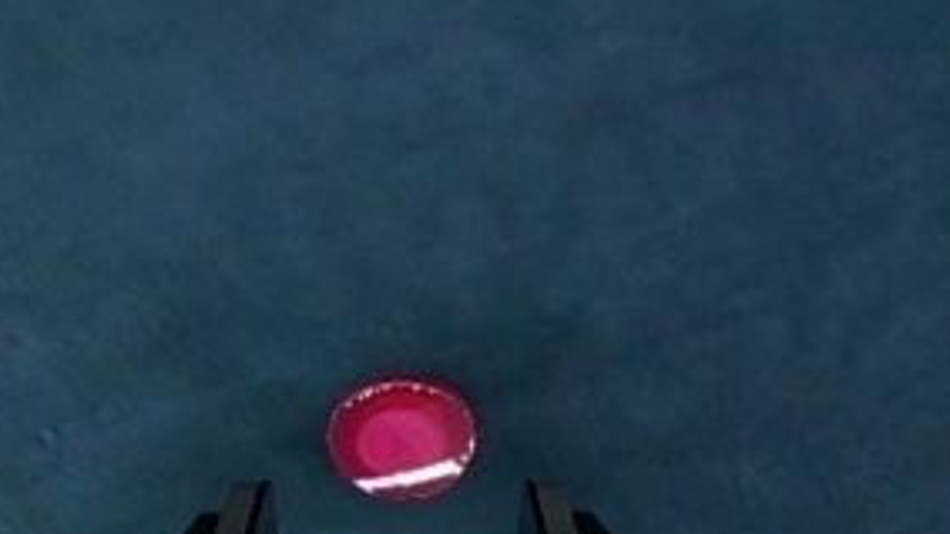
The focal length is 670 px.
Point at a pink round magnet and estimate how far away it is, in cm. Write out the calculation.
Location: (407, 424)
Edges: (329, 436), (472, 436)
Apparent size = 472 - 329 = 143 px
Actual size: about 2.9 cm
Distance = focal length * actual size / apparent size = 670 * 2.9 / 143 = 13.6 cm
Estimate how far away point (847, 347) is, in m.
0.134
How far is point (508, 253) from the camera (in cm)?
12.6
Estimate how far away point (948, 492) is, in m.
0.150
